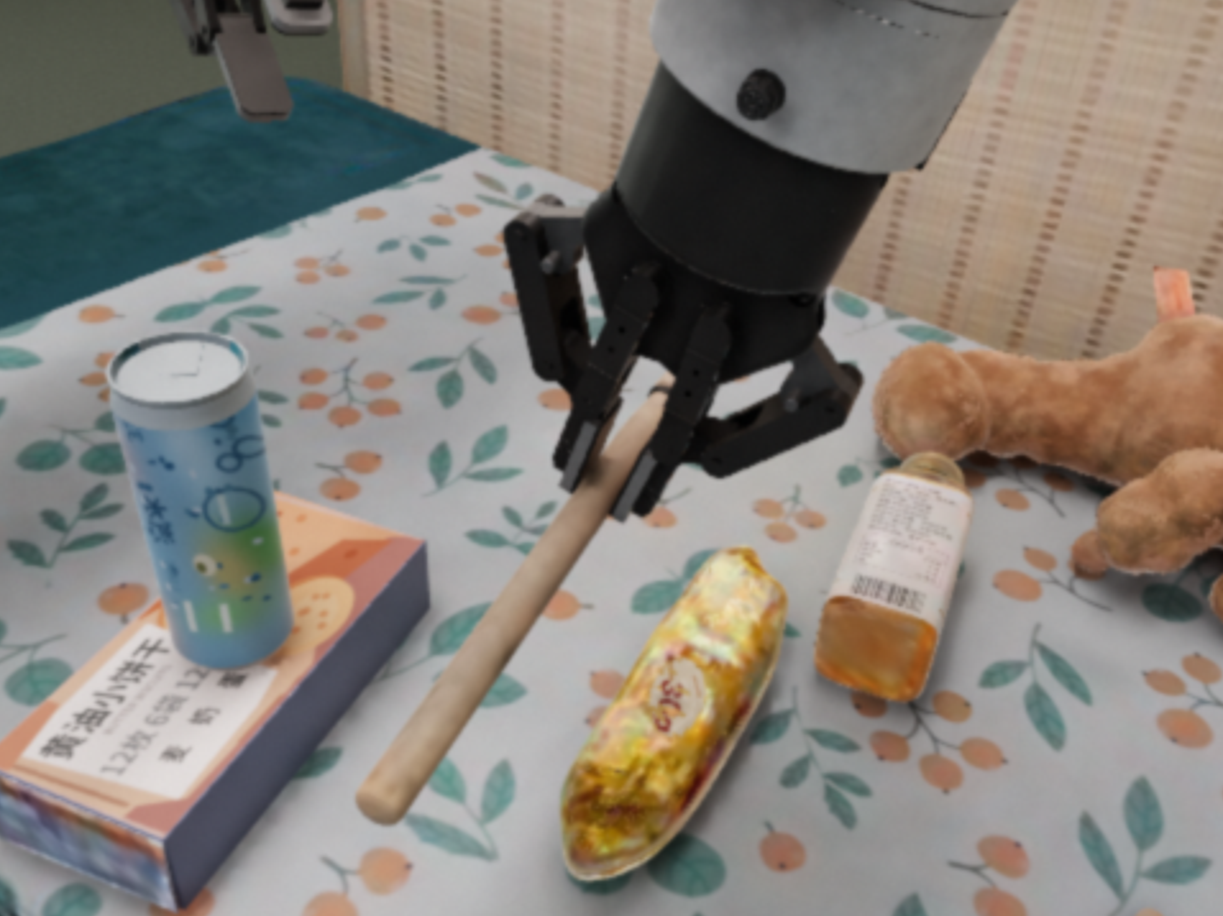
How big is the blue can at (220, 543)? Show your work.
Physical size ~ 15.1 cm
Edge pixels: (167, 332), (251, 667)
Apparent size = sqrt((251 - 167)**2 + (667 - 332)**2) = 345 px
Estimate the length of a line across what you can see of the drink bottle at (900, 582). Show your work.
Physical size ~ 5.7 cm
Edge pixels: (842, 564), (951, 598)
Apparent size = sqrt((951 - 842)**2 + (598 - 564)**2) = 114 px
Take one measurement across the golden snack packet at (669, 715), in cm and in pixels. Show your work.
Physical size ~ 5.9 cm
Edge pixels: (622, 686), (728, 753)
Apparent size = sqrt((728 - 622)**2 + (753 - 686)**2) = 125 px
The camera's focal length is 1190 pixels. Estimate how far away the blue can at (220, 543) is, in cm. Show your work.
Distance from the camera = focal length * physical size / apparent size = 1190 * 15.1 / 345 = 52.1 cm
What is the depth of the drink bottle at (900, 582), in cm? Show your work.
Distance from the camera = focal length * physical size / apparent size = 1190 * 5.7 / 114 = 59.5 cm
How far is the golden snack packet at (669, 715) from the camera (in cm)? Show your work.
Distance from the camera = focal length * physical size / apparent size = 1190 * 5.9 / 125 = 56.2 cm
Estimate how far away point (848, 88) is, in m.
0.294
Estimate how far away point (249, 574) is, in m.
0.499
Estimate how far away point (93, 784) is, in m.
0.479
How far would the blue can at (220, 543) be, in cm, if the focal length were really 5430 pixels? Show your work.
Distance from the camera = focal length * physical size / apparent size = 5430 * 15.1 / 345 = 237.7 cm
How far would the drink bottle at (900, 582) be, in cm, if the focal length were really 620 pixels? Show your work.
Distance from the camera = focal length * physical size / apparent size = 620 * 5.7 / 114 = 31.0 cm
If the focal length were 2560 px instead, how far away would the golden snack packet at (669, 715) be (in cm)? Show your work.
Distance from the camera = focal length * physical size / apparent size = 2560 * 5.9 / 125 = 120.8 cm
